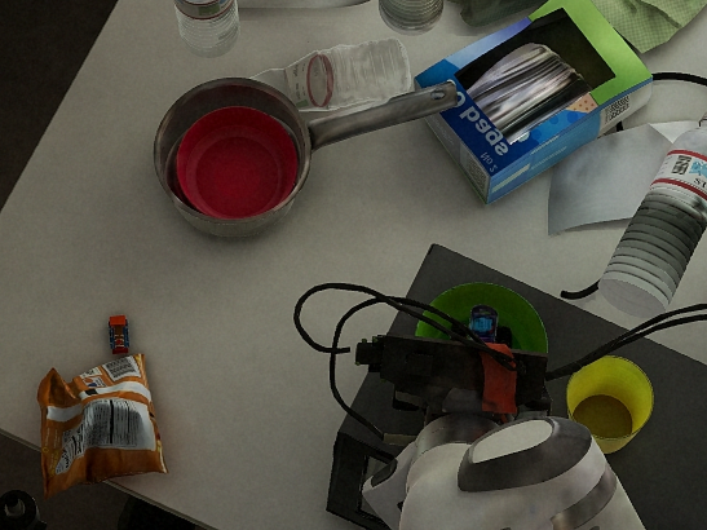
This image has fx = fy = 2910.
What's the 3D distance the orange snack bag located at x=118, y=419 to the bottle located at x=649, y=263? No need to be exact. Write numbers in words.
fifty-three centimetres
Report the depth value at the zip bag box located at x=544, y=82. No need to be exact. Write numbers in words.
two hundred eighty-seven centimetres
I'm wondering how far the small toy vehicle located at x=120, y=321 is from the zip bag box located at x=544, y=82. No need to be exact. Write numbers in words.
forty-eight centimetres
